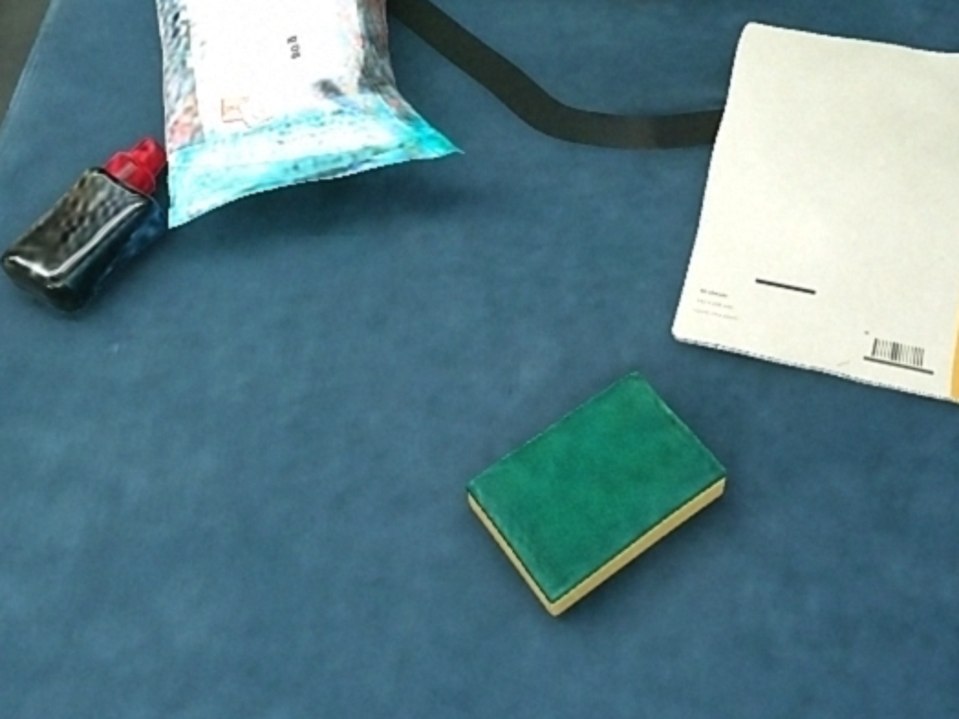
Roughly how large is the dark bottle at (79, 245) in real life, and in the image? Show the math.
Physical span ≈ 7.9 cm
Endpoints: (31, 294), (137, 188)
Apparent span = √((137 − 31)² + (294 − 188)²) = 150 px
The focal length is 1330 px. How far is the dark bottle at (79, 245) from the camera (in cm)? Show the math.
Distance from the camera = focal length × physical span ÷ apparent span = 1330 × 7.9 ÷ 150 = 70.0 cm
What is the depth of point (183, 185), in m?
0.710
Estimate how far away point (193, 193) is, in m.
0.706
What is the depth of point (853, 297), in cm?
66.2
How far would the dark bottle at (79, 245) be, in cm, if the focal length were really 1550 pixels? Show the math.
Distance from the camera = focal length × physical span ÷ apparent span = 1550 × 7.9 ÷ 150 = 81.6 cm
